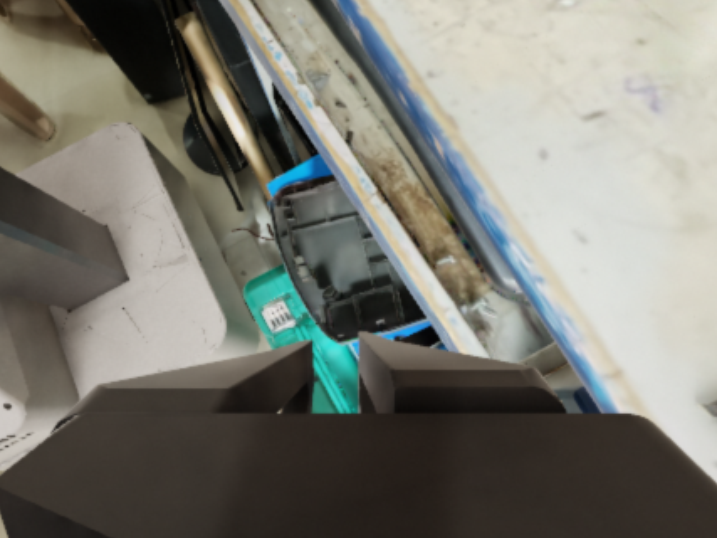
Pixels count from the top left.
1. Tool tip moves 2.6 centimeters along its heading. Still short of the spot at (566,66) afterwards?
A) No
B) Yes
B
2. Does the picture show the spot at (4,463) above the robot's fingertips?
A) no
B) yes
A
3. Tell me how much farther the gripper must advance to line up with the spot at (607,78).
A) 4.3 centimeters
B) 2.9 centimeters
A
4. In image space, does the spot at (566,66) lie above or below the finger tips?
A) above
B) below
A
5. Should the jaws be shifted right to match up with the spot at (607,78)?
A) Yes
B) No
A
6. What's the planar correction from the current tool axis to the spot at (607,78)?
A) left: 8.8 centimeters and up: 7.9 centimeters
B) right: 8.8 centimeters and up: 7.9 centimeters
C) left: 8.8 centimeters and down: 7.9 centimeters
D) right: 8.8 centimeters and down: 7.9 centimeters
B
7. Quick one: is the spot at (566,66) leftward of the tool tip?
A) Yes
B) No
B
